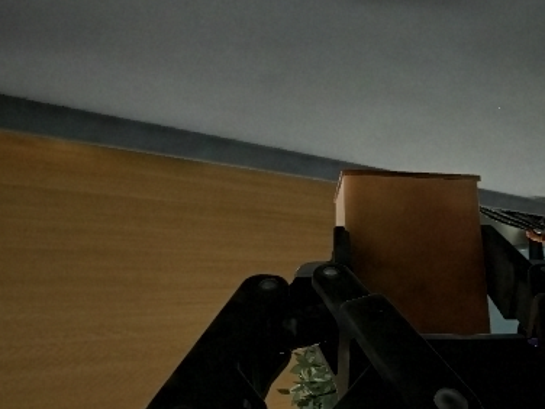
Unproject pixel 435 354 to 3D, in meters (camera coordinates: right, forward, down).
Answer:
(0.034, 0.077, 0.031)

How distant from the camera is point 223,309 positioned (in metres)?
0.11

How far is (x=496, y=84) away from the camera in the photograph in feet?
0.79

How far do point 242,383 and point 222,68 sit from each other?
0.21m

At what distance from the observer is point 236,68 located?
0.25 meters

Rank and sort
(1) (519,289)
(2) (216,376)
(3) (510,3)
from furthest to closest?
(3) (510,3) → (1) (519,289) → (2) (216,376)

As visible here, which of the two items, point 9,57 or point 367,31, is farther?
point 9,57

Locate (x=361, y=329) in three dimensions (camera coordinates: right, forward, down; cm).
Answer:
(2.1, 8.7, 2.9)

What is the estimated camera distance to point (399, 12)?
183 millimetres

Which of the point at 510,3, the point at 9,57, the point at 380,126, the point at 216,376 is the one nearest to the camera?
the point at 216,376

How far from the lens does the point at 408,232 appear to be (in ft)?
0.49

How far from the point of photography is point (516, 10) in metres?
0.17

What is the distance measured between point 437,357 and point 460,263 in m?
0.08

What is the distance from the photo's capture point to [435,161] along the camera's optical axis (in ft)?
1.33

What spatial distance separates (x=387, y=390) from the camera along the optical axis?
77mm

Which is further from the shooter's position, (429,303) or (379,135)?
(379,135)

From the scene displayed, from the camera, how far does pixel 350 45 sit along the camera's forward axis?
21.4 centimetres

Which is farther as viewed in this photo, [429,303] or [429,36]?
[429,36]

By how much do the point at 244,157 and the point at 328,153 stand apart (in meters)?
0.09

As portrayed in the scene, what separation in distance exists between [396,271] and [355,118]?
19.3 centimetres

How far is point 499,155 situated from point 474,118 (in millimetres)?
114

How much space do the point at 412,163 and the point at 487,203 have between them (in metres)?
0.19

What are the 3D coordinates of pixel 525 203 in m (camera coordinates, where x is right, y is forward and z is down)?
(0.399, 0.555, -0.001)
